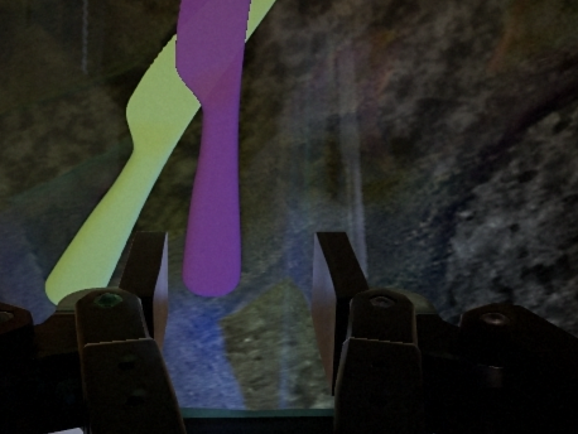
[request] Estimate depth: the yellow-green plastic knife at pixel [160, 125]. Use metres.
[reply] 0.276 m
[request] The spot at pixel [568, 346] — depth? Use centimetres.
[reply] 13.2 cm
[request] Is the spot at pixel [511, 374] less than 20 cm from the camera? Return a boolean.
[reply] true
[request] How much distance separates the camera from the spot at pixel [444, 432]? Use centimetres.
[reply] 14.3 cm
